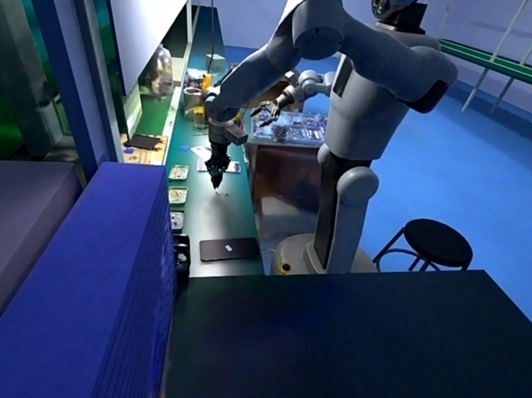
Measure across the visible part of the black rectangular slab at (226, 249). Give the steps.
True size ~ 16.4 cm
Endpoints: (199, 251), (258, 247)
Apparent size = sqrt((258 - 199)**2 + (251 - 247)**2) = 59 px
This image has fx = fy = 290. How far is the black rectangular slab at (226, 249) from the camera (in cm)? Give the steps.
Depth = focal length * true size / apparent size = 290 * 16.4 / 59 = 80.6 cm
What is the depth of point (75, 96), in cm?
41.2
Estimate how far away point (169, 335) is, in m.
0.618
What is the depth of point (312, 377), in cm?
58.6
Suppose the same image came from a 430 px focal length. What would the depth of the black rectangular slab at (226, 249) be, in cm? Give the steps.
Depth = focal length * true size / apparent size = 430 * 16.4 / 59 = 119.5 cm
